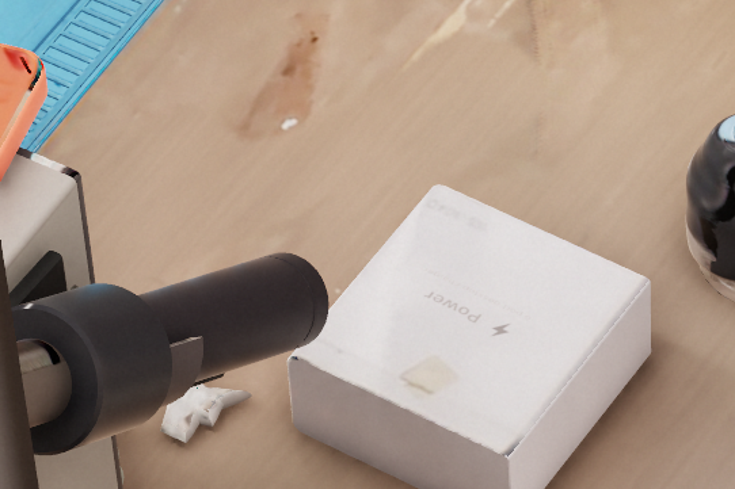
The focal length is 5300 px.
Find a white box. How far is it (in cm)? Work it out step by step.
Location: (469, 300)
Edges: (343, 292), (601, 415)
Size in pixels = sqrt((601 - 343)**2 + (415 - 292)**2) = 286 px
Physical size ~ 9.1 cm
Distance = focal length * physical size / size in pixels = 5300 * 9.1 / 286 = 168.6 cm
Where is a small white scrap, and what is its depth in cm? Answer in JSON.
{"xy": [191, 409], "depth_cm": 169.7}
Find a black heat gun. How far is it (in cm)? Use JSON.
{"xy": [77, 389], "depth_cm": 149.0}
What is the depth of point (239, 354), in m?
1.57
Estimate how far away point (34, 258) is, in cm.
153.7
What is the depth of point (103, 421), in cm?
149.5
